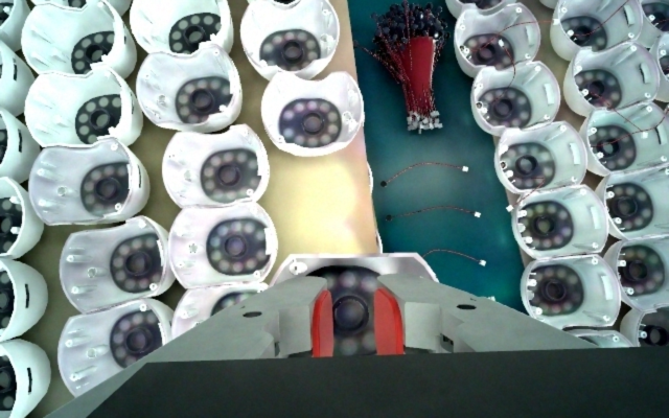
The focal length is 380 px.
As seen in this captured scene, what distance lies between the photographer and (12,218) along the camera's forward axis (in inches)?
12.51

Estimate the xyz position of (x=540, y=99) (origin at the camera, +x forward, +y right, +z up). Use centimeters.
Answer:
(37.7, 20.6, 10.9)

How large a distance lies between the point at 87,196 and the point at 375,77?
29.7cm

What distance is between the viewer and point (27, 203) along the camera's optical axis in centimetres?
29.6

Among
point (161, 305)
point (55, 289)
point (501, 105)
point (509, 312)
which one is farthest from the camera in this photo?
point (501, 105)

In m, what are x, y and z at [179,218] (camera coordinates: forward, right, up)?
(0.291, -0.119, -0.008)

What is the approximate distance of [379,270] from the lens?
19.6 cm

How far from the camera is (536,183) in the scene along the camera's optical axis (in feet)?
1.24

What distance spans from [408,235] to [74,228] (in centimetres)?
30.2

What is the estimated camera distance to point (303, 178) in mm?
333

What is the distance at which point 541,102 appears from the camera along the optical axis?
0.38 meters

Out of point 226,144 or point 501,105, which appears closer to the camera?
point 226,144

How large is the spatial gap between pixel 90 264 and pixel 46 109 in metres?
0.14

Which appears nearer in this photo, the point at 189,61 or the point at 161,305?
the point at 161,305

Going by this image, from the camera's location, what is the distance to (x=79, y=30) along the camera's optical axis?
1.130 ft

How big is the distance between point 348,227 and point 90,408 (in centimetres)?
26.6

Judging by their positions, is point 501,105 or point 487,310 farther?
point 501,105

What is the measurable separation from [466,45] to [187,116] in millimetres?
292

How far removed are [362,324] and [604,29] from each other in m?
0.42

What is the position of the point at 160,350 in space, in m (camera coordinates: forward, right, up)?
(0.091, -0.042, -0.034)

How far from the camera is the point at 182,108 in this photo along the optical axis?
1.109ft

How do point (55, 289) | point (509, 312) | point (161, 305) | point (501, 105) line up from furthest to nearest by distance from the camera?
point (501, 105) > point (55, 289) > point (161, 305) > point (509, 312)

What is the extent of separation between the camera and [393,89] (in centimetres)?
39.8
